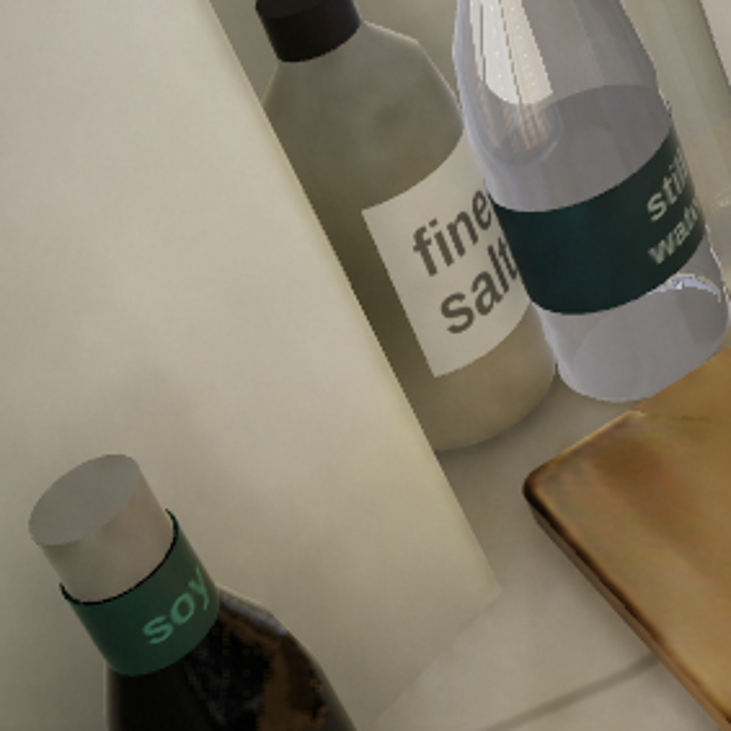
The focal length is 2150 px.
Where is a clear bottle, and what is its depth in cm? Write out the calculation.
Pixel: (628, 257)
Endpoints: (491, 198), (679, 129)
Span in the image = sqrt((679 - 491)^2 + (198 - 129)^2) = 200 px
Physical span ≈ 8.0 cm
Depth = focal length * physical span / span in the image = 2150 * 8.0 / 200 = 86.0 cm
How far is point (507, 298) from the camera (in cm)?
88.9
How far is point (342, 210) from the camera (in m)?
0.85
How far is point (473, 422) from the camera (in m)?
0.90
